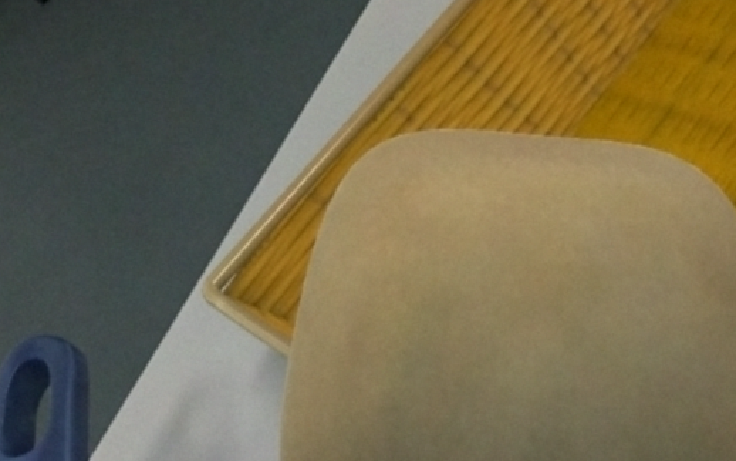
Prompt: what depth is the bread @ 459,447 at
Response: 7.6 cm.

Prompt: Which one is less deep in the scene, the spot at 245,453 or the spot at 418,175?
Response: The spot at 418,175.

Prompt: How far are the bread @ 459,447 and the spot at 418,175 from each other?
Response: 3.5 cm.

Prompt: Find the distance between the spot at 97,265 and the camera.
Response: 162.5 cm.

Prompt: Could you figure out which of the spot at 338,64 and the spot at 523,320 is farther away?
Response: The spot at 338,64.

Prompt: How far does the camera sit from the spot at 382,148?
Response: 10.0 cm.

